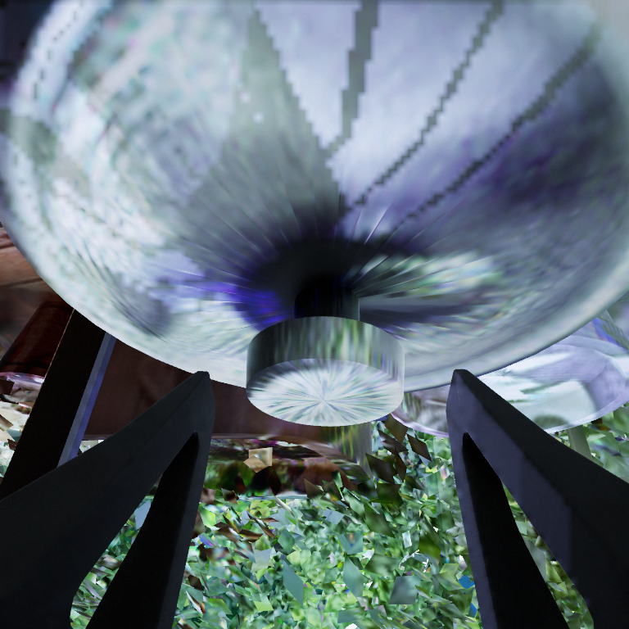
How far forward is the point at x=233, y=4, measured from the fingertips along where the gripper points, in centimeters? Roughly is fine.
Roughly 1 cm.
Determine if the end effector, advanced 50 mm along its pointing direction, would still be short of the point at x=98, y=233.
No.
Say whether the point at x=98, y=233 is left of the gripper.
Yes.
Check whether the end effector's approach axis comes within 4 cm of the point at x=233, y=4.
No.
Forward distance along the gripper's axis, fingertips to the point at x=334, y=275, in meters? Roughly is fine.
Roughly 0.02 m.
